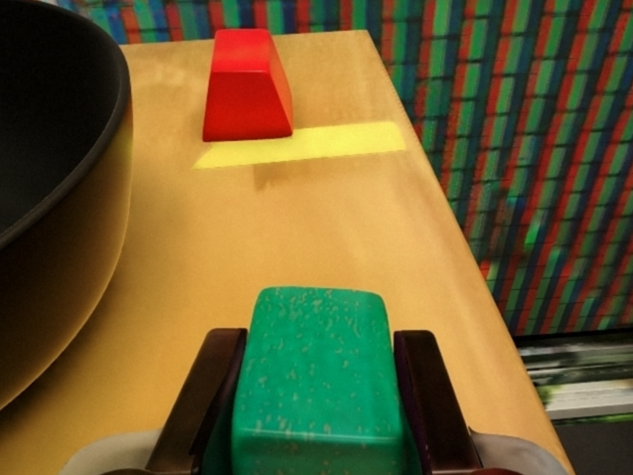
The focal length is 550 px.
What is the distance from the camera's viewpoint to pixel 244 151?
9.31 inches

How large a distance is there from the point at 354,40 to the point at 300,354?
263mm

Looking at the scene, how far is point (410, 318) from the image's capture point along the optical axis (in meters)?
0.17

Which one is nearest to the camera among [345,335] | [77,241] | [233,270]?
[345,335]

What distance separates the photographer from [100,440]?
0.08 metres

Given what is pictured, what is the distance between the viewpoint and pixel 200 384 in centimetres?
8.5

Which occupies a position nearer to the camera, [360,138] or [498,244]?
[360,138]

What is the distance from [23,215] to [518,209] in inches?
23.96

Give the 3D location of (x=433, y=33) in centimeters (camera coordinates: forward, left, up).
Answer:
(54.1, -11.6, 20.3)

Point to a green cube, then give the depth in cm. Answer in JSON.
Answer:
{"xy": [311, 411], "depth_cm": 8.0}

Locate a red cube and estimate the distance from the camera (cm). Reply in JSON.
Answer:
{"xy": [257, 70], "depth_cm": 22.0}

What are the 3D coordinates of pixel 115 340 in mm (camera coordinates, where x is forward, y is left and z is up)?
(168, 59, -30)

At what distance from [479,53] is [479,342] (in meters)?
0.47

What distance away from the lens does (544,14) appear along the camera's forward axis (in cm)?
53.5

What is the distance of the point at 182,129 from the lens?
250 mm

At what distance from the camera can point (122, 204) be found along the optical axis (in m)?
0.14

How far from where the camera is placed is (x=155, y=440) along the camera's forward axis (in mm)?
77

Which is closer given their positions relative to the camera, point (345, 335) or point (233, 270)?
point (345, 335)

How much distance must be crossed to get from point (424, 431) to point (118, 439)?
42 millimetres
